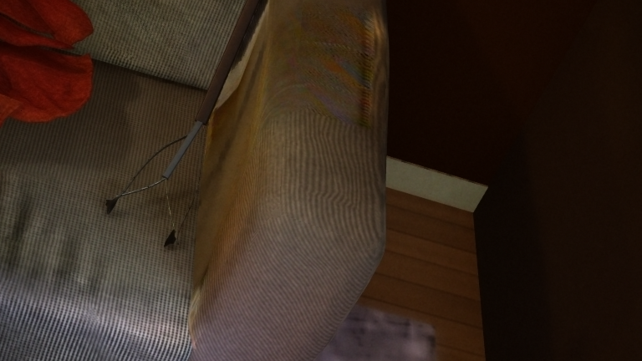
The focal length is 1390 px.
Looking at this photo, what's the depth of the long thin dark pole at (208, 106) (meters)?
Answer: 2.4 m
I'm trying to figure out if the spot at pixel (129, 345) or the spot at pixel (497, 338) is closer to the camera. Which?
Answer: the spot at pixel (129, 345)
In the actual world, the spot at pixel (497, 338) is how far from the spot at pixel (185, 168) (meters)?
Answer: 0.9 m
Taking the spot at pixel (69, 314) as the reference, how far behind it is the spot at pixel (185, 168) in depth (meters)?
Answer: 0.4 m
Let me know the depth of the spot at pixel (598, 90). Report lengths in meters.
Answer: 2.9 m
